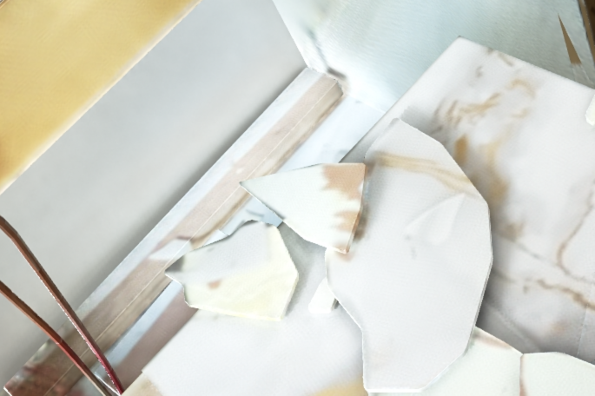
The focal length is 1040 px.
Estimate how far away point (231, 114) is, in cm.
80.6
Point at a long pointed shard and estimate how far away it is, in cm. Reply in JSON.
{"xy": [311, 207], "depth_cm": 39.6}
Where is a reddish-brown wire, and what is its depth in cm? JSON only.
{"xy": [33, 263], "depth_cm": 37.4}
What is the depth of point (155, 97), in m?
0.75
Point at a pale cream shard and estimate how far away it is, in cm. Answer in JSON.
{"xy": [240, 289], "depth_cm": 38.7}
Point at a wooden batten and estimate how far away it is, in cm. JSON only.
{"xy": [107, 306], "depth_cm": 75.6}
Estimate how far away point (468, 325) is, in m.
0.34
